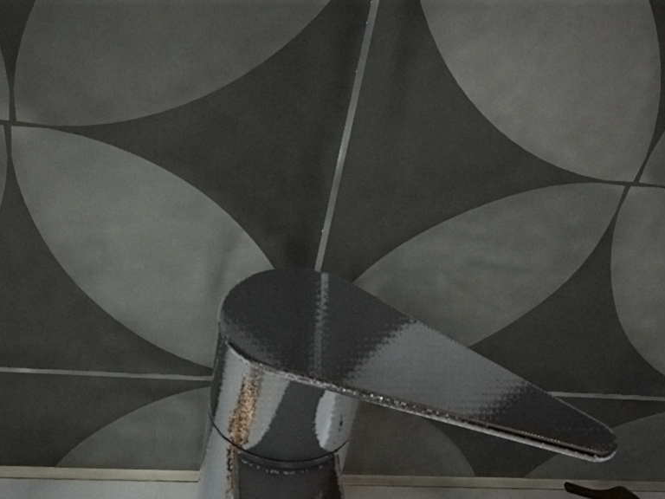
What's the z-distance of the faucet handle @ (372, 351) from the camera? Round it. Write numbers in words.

Twenty-five centimetres.

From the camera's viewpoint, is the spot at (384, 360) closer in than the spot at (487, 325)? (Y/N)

Y.

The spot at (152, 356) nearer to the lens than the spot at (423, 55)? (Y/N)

N.

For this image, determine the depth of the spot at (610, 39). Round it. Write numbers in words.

Twenty-nine centimetres.

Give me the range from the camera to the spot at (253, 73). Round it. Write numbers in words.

Twenty-eight centimetres.

